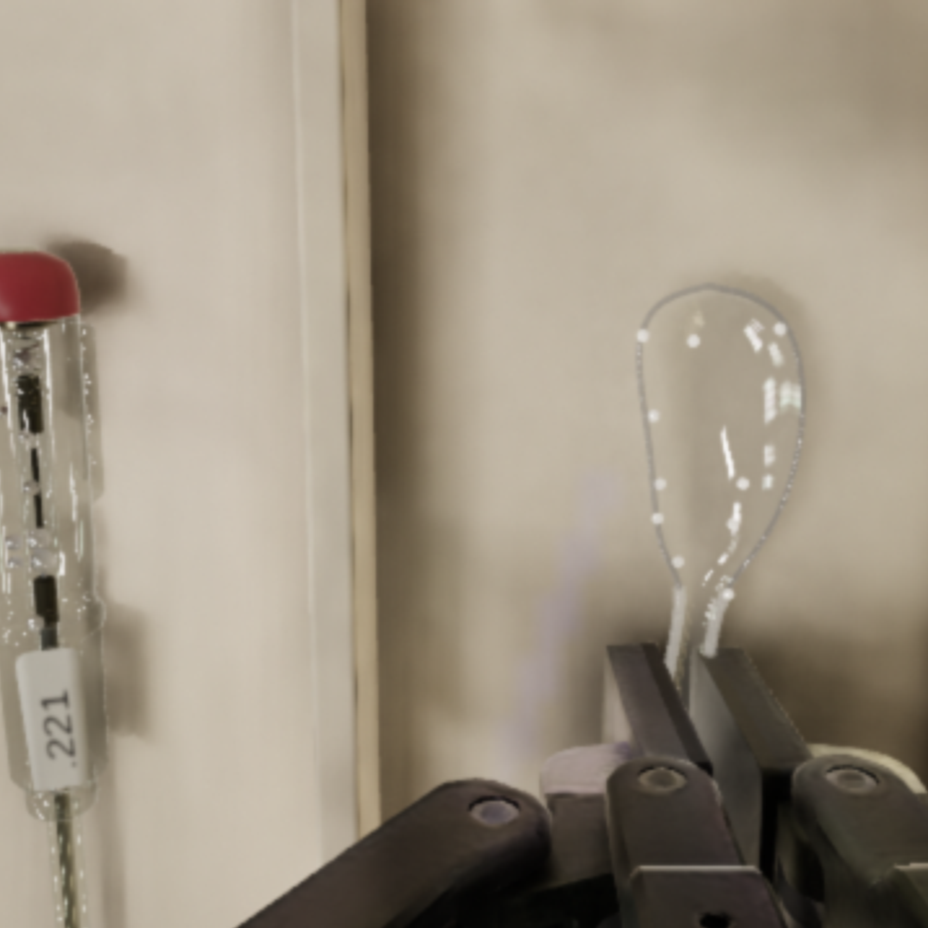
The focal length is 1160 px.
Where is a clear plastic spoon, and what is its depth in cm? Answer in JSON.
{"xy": [732, 377], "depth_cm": 15.8}
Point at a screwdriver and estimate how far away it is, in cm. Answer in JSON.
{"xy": [29, 550], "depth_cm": 15.1}
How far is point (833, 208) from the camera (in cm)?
15.8
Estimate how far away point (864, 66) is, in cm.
15.4
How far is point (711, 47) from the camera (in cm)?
15.4
